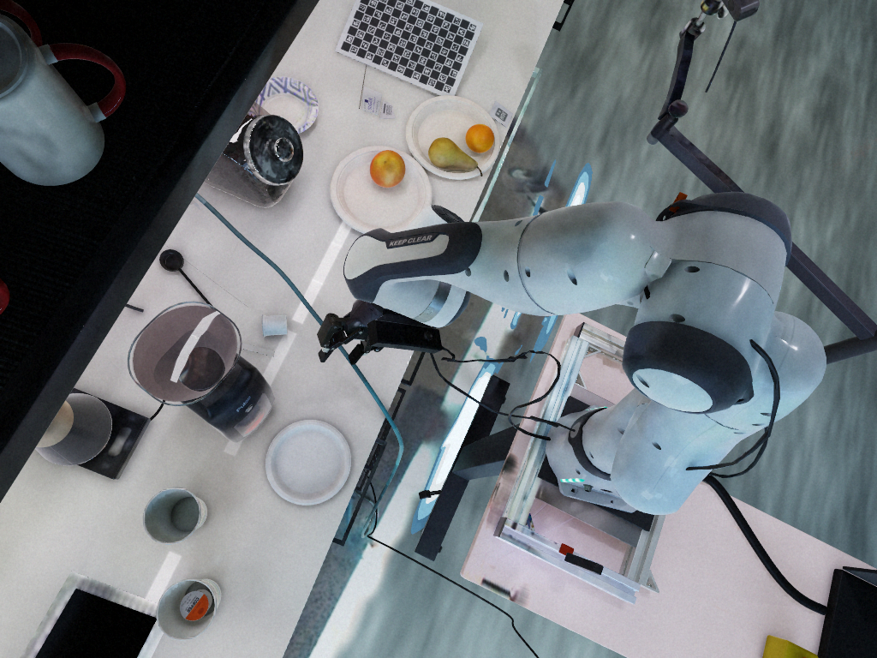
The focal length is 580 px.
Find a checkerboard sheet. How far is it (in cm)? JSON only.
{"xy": [421, 56], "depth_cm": 137.1}
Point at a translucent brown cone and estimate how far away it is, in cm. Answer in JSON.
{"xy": [164, 362], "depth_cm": 77.9}
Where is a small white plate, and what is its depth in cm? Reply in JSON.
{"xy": [315, 461], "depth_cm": 110.1}
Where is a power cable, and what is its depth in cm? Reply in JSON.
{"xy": [397, 436], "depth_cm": 117.4}
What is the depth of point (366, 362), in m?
1.172
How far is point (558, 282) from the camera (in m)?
0.550
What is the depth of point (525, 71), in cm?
144.3
